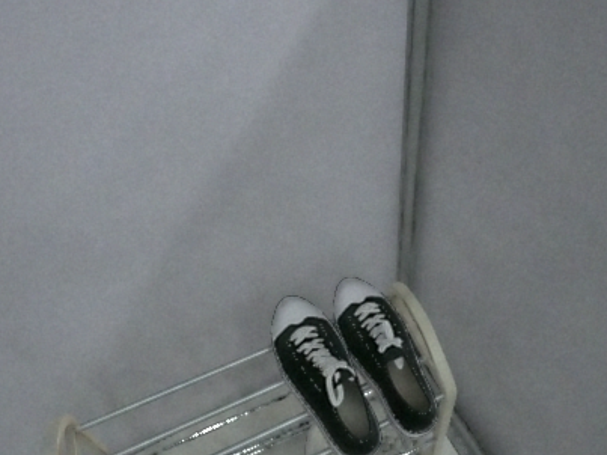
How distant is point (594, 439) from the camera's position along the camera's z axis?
63.9 centimetres

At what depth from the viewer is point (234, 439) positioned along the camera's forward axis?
1049 mm

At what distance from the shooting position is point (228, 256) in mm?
809

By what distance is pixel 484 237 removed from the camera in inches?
28.47

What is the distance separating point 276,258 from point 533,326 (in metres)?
0.41

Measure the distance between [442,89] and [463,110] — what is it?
1.95 inches

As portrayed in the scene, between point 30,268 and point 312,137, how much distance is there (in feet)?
1.22

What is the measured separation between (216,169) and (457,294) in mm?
456

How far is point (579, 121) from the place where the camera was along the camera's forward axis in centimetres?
47.4

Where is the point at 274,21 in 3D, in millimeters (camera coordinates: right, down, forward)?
(-26, -221, 590)

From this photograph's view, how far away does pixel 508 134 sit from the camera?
1.927 feet

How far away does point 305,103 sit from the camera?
0.68m

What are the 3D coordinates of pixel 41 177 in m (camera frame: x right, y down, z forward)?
(-0.265, -0.052, 0.612)

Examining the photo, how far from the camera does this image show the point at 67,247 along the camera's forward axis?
27.03 inches

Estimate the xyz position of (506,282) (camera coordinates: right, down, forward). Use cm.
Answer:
(29.0, 7.8, 70.8)

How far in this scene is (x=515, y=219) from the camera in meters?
0.63

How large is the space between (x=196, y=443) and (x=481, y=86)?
0.84m
